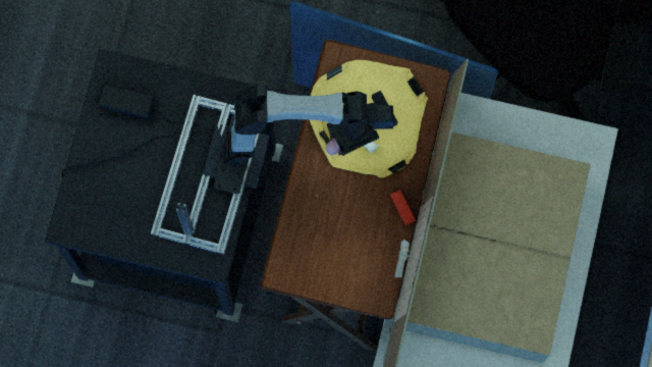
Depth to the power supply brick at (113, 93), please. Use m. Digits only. 4.66
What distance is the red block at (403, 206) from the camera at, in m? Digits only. 4.54
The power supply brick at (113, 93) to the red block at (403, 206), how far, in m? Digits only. 0.81
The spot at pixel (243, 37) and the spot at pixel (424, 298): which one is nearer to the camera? spot at pixel (424, 298)
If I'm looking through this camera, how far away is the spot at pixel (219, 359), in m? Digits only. 5.17
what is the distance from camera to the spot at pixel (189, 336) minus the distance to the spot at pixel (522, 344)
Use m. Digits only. 0.73
